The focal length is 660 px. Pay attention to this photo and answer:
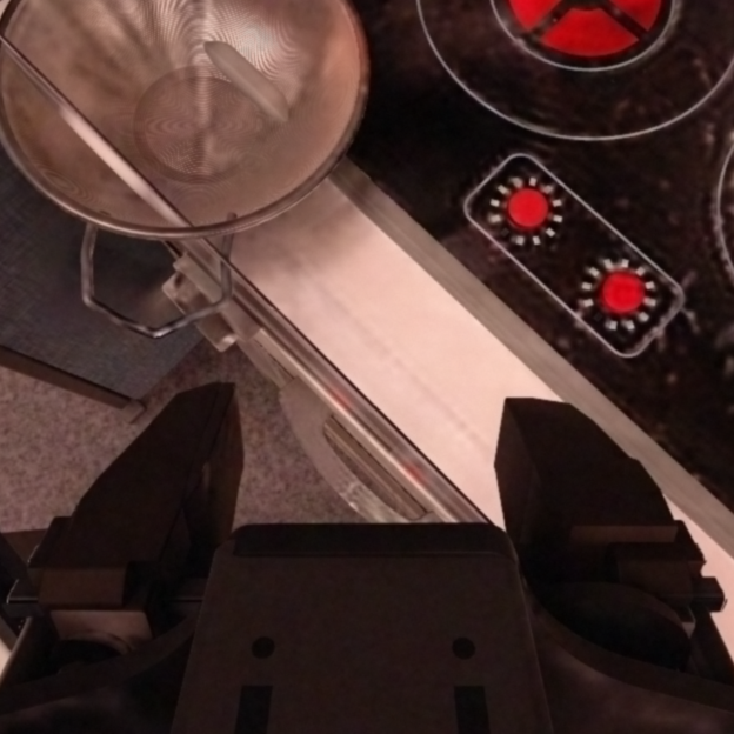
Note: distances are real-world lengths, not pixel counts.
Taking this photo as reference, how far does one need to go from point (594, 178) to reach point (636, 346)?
5.3 cm

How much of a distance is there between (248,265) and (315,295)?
22 mm

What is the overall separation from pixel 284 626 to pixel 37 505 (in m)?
0.858

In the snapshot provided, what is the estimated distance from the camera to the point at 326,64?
195 mm

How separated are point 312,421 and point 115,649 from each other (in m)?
0.250

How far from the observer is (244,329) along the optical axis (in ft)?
0.821

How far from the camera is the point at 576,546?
91 mm

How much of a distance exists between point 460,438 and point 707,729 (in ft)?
0.381

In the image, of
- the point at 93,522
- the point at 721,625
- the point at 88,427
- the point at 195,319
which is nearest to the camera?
the point at 93,522

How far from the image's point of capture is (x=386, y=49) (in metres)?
0.209

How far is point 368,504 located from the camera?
1.089 feet

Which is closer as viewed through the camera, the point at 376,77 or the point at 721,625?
the point at 721,625

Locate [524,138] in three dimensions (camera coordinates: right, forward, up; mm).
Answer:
(49, 204, 71)

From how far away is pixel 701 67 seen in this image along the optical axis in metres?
0.211

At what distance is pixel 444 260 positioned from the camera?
0.195 meters

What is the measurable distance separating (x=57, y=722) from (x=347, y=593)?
0.146 ft

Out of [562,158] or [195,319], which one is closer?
[195,319]

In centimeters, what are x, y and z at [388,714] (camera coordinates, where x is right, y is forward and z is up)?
(0.2, 4.9, -2.6)

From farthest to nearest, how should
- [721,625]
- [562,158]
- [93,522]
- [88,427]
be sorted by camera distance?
[88,427], [562,158], [721,625], [93,522]

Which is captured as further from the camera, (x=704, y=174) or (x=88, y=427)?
(x=88, y=427)

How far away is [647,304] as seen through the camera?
0.195m

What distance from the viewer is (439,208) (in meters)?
0.199

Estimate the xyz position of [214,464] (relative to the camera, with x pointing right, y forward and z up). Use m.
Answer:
(-0.026, 0.111, -0.016)
